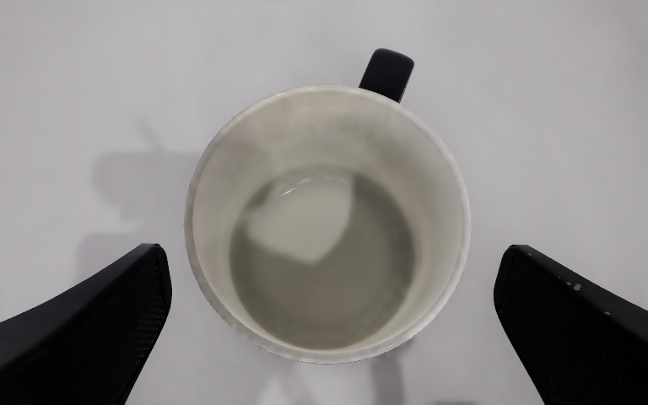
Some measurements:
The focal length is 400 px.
What's the spatial distance between the cup located at column 286, row 218 and the spot at pixel column 578, row 191?
1. 90 mm
2. 30 mm
3. 52 mm
4. 155 mm
4. 155 mm
How far does the spot at pixel column 5, row 86 lie from the point of view of this shot?
1. 670 mm
2. 221 mm
3. 320 mm
4. 463 mm
2. 221 mm
Work out how far the cup located at column 286, row 218 is from the camera's viewpoint.
1. 304 mm
2. 131 mm
3. 199 mm
3. 199 mm
Is the spot at pixel column 607, row 14 farther from the camera than the spot at pixel column 578, row 191?
1. Yes
2. No
1. Yes
If you stretched a string from the spot at pixel column 607, row 14 straight to the spot at pixel column 594, row 131, how long would it be?
1. 82 mm
2. 46 mm
1. 82 mm
Judging from the image, how far is the spot at pixel column 5, row 86 from the spot at pixel column 18, row 116?
21 mm
